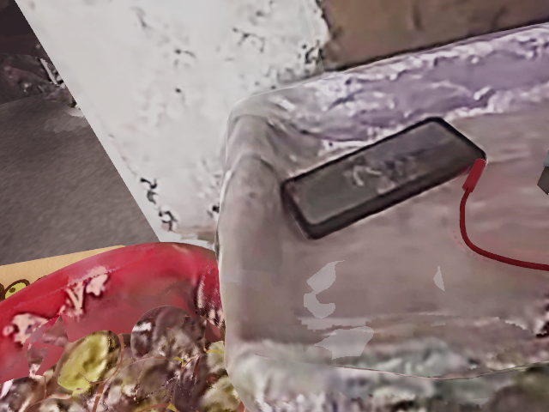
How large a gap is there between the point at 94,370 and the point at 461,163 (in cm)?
38.9

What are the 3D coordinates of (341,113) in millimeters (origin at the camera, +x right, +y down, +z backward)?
(64, -88, -508)

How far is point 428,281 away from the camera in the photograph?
1.190ft

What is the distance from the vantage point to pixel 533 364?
9.63 inches

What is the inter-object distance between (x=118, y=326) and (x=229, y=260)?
0.33m

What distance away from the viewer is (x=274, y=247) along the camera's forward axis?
411 mm

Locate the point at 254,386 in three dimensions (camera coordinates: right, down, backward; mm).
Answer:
(-11, 96, -282)

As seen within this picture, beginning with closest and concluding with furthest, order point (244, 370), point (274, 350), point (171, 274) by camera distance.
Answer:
point (244, 370), point (274, 350), point (171, 274)

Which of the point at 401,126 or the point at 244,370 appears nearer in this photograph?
the point at 244,370

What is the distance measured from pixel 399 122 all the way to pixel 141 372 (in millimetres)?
331

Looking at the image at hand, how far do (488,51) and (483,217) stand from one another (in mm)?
164

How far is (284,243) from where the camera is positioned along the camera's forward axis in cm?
42.6

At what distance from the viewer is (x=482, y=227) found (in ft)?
1.26

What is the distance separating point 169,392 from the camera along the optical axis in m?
0.48

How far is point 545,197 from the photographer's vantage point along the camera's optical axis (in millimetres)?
390

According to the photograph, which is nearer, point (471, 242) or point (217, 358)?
point (471, 242)

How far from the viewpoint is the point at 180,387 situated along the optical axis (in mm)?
454
